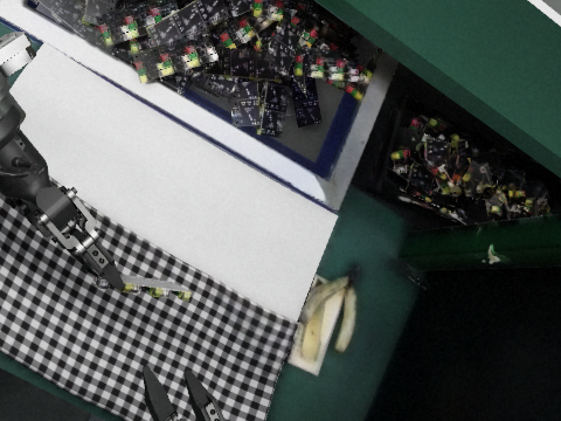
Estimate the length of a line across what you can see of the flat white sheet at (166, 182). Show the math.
Physical span ≈ 15.3 cm
Edges: (136, 233), (195, 135)
Span in the image = √((195 - 136)² + (233 - 135)²) = 114 px
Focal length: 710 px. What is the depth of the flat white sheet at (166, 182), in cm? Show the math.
Depth = focal length × physical span / span in the image = 710 × 15.3 / 114 = 95.3 cm
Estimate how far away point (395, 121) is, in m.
1.02
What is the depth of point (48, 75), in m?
0.88
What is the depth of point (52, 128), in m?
0.88
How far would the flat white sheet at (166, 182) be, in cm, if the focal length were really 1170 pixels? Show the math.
Depth = focal length × physical span / span in the image = 1170 × 15.3 / 114 = 157.0 cm
